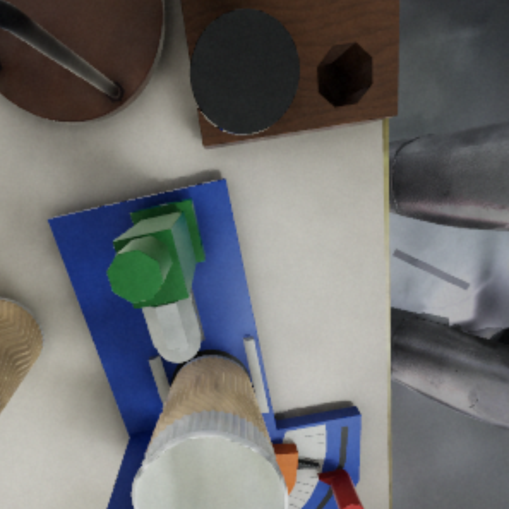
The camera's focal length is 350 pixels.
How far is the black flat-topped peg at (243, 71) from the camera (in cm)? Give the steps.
Actual span ≈ 4.0 cm
Edges: (190, 71), (299, 71)
Apparent span = 299 − 190 = 109 px
Distance from the camera = focal length × actual span ÷ apparent span = 350 × 4.0 ÷ 109 = 12.8 cm
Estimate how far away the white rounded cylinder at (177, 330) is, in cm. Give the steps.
Actual span ≈ 2.2 cm
Edges: (151, 337), (198, 326)
Apparent span = √((198 − 151)² + (337 − 326)²) = 48 px
Distance from the camera = focal length × actual span ÷ apparent span = 350 × 2.2 ÷ 48 = 16.0 cm
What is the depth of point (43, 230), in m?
0.218
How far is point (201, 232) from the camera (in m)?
0.206
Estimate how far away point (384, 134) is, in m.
0.202
